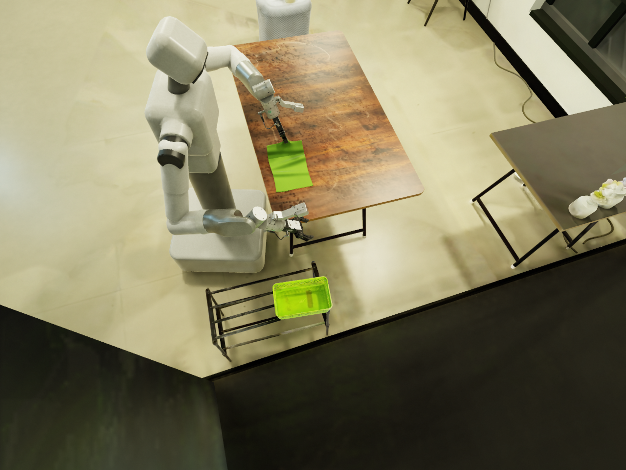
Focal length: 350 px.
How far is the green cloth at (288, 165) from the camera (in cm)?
165.3
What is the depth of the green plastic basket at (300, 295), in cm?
161.7
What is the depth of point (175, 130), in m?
1.141
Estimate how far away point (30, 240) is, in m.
2.204
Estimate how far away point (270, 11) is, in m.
2.550
